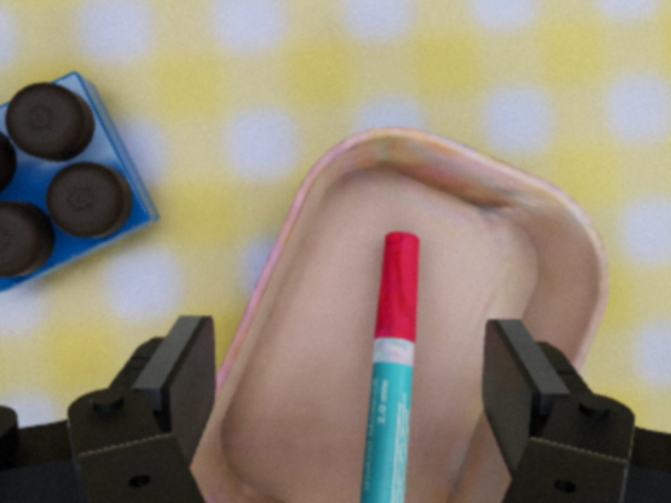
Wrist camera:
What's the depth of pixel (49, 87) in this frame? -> around 24.4 centimeters
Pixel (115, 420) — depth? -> around 10.6 centimeters
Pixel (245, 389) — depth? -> around 28.5 centimeters
